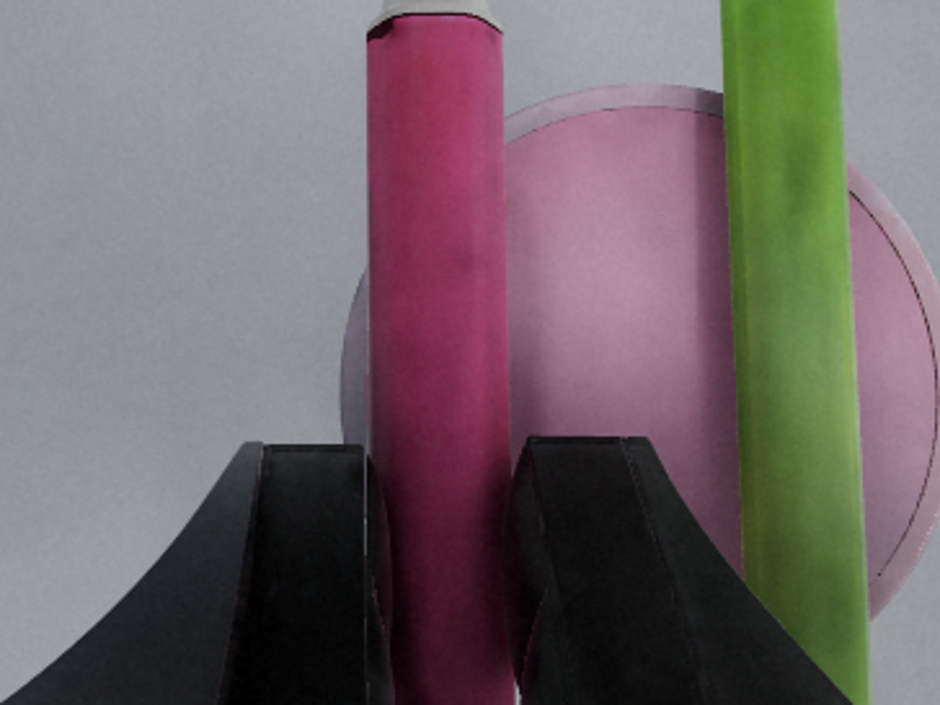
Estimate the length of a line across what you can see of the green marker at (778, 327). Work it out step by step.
Real size ≈ 1.4 cm
Endpoints: (733, 330), (854, 324)
Size in pixels = √((854 - 733)² + (330 - 324)²) = 121 px
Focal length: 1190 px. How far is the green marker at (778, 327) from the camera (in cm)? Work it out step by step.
Depth = focal length × real size / size in pixels = 1190 × 1.4 / 121 = 13.8 cm
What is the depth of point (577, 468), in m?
0.114
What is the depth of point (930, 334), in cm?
15.3
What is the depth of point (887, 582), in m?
0.149
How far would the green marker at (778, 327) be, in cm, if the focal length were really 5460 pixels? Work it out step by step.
Depth = focal length × real size / size in pixels = 5460 × 1.4 / 121 = 63.2 cm
